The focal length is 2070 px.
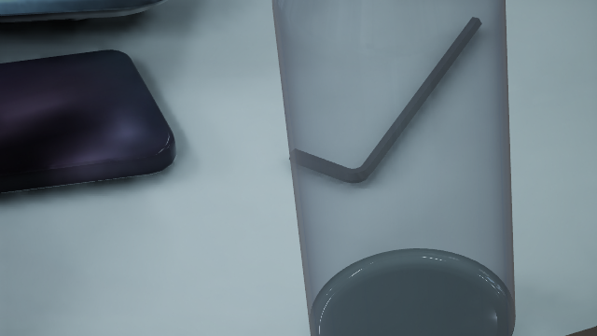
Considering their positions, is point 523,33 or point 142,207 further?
point 523,33

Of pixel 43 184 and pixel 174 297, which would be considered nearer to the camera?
pixel 174 297

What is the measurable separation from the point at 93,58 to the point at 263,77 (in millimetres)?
57

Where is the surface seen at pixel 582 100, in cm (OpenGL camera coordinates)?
(9.1, 2.2, -66.1)

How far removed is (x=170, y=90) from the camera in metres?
0.685

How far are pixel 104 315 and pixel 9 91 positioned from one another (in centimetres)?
10.9

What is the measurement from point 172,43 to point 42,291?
12.7cm

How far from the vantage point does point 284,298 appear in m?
0.600

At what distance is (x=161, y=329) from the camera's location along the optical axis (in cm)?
59.4

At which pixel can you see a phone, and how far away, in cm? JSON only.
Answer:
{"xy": [108, 112], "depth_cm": 66.2}

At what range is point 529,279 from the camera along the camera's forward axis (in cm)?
59.7

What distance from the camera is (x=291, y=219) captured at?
2.057ft

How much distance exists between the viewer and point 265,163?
65.0cm

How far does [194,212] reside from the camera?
634 mm

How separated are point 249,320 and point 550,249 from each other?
91 mm

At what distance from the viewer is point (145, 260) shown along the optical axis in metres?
0.618

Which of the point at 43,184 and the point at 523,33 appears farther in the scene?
the point at 523,33

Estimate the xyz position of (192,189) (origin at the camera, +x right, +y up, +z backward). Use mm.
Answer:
(-33, -7, -643)
